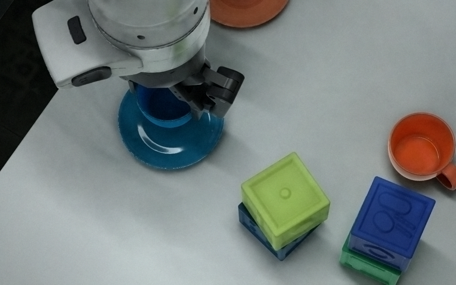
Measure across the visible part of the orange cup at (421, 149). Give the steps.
Actual span ≈ 6.1 cm
Opposite edges: (421, 112), (421, 180)
Apparent span = 180 - 112 = 68 px
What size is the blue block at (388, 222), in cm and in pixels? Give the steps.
Actual span ≈ 5.3 cm
Opposite edges: (360, 210), (420, 236)
Apparent span = sqrt((420 - 360)^2 + (236 - 210)^2) = 65 px
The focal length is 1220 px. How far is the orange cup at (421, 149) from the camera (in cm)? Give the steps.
Depth = focal length * actual span / apparent span = 1220 * 6.1 / 68 = 109.4 cm
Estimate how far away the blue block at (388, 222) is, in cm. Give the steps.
Depth = focal length * actual span / apparent span = 1220 * 5.3 / 65 = 99.5 cm
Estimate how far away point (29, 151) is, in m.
1.130
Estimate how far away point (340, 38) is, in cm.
115.4
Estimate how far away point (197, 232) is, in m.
1.101
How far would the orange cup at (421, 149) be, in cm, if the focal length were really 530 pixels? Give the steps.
Depth = focal length * actual span / apparent span = 530 * 6.1 / 68 = 47.5 cm
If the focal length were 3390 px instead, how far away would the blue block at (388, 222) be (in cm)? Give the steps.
Depth = focal length * actual span / apparent span = 3390 * 5.3 / 65 = 276.4 cm
